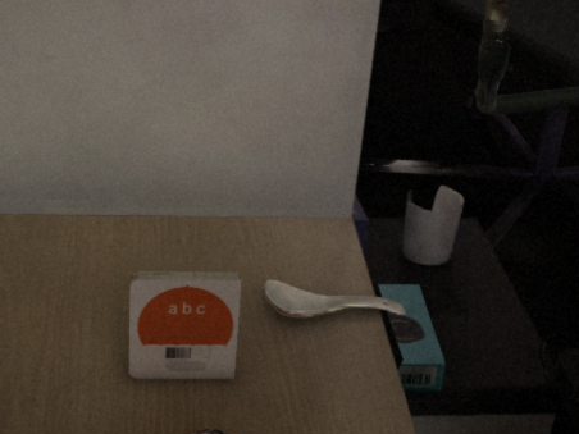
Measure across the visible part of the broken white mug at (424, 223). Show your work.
Actual size: about 6.8 cm
Opposite edges: (404, 222), (458, 227)
Size in pixels = sqrt((458 - 404)^2 + (227 - 222)^2) = 54 px
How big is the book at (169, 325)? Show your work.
Actual size: about 9.0 cm
Opposite edges: (129, 325), (237, 325)
Size in pixels = 237 - 129 = 108 px
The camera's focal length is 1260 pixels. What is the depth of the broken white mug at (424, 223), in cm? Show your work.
Distance = focal length * actual size / size in pixels = 1260 * 6.8 / 54 = 158.7 cm
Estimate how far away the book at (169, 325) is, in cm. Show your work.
Distance = focal length * actual size / size in pixels = 1260 * 9.0 / 108 = 105.0 cm
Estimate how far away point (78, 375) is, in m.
1.07
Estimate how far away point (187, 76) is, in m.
1.30
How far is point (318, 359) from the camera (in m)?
1.10
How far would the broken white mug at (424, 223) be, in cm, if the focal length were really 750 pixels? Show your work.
Distance = focal length * actual size / size in pixels = 750 * 6.8 / 54 = 94.4 cm
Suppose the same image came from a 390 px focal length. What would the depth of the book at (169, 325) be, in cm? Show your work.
Distance = focal length * actual size / size in pixels = 390 * 9.0 / 108 = 32.5 cm
